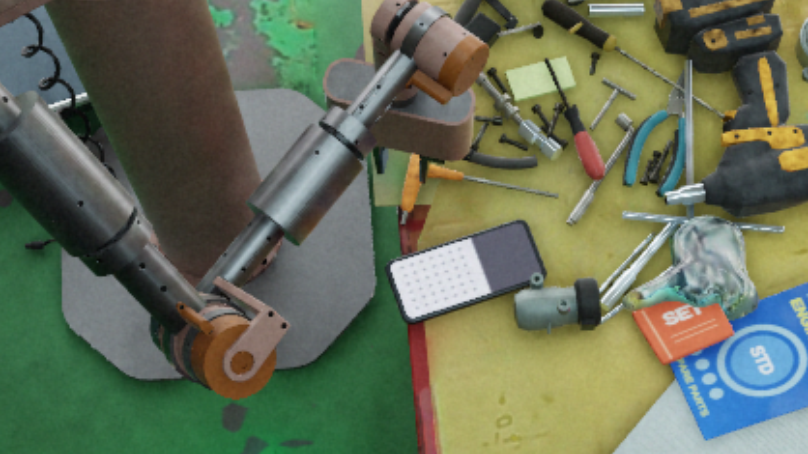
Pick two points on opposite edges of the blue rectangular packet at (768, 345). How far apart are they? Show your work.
Real span ≈ 12.1 cm
Opposite edges: (755, 309), (793, 411)
Span in the image = √((793 − 755)² + (411 − 309)²) = 109 px
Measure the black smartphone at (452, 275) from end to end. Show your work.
Real span ≈ 16.5 cm
Opposite edges: (394, 295), (537, 247)
Span in the image = √((537 − 394)² + (295 − 247)²) = 151 px
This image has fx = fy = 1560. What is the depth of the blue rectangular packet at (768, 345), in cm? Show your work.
Depth = focal length × real span / span in the image = 1560 × 12.1 / 109 = 173.2 cm
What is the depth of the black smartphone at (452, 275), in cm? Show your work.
Depth = focal length × real span / span in the image = 1560 × 16.5 / 151 = 170.5 cm
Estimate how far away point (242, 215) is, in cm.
224.2
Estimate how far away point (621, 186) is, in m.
1.743
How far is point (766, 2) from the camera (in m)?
1.737
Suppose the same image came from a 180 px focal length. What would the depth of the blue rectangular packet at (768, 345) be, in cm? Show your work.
Depth = focal length × real span / span in the image = 180 × 12.1 / 109 = 20.0 cm
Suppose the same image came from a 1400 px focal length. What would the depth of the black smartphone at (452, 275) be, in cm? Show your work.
Depth = focal length × real span / span in the image = 1400 × 16.5 / 151 = 153.0 cm
